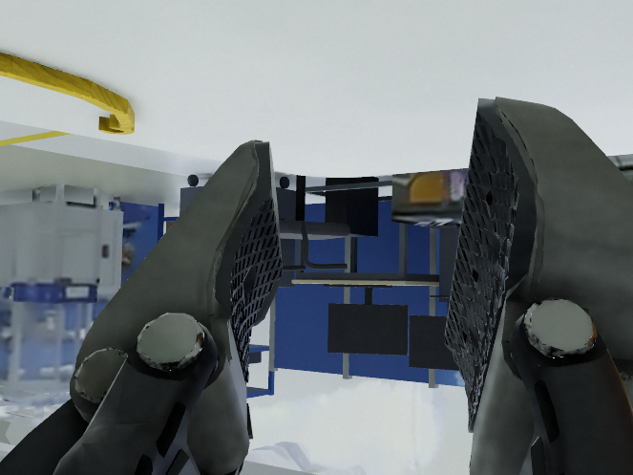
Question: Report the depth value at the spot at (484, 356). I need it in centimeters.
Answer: 11.0 cm

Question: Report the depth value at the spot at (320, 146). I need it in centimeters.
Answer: 51.4 cm

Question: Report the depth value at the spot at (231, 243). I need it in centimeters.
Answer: 10.8 cm

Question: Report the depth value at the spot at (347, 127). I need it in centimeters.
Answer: 44.5 cm

